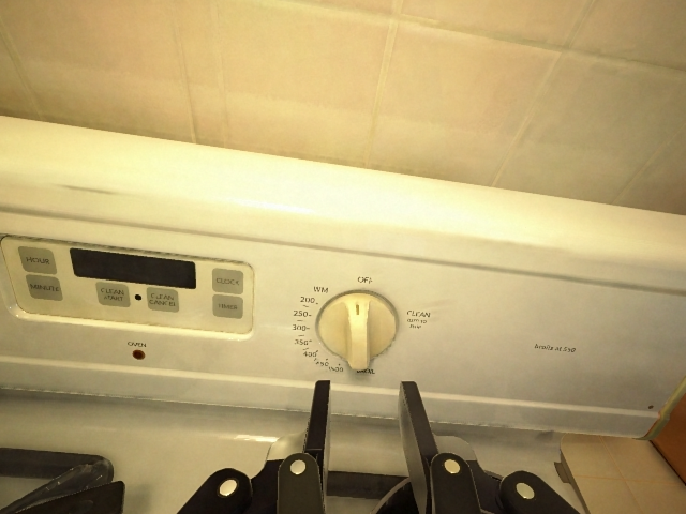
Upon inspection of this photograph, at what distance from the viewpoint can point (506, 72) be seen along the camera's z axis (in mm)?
210

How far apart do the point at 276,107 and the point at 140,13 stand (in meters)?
0.093

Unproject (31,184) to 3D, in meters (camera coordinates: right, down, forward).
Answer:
(-0.163, -0.038, 0.164)

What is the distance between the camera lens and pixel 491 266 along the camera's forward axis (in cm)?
19.1

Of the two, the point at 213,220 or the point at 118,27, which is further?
the point at 118,27

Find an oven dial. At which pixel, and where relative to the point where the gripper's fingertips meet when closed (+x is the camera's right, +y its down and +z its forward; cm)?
(358, 326), offset (0.0, -2.2, 4.4)

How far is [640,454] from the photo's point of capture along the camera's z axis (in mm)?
358

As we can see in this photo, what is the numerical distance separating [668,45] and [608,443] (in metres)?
0.399

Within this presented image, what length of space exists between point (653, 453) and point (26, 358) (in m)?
0.608

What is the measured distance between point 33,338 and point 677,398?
45.8 centimetres

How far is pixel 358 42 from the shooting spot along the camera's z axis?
0.201 metres

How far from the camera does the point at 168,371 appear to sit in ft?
0.704

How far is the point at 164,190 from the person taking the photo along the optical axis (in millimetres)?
169

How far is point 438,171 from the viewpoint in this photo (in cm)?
25.9

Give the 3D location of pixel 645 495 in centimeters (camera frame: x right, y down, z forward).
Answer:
(31.5, 24.8, 32.6)

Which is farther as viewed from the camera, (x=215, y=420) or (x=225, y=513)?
(x=215, y=420)

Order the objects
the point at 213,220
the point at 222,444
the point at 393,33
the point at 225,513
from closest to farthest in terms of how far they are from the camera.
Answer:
the point at 225,513
the point at 213,220
the point at 393,33
the point at 222,444

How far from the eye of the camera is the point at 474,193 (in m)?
0.213
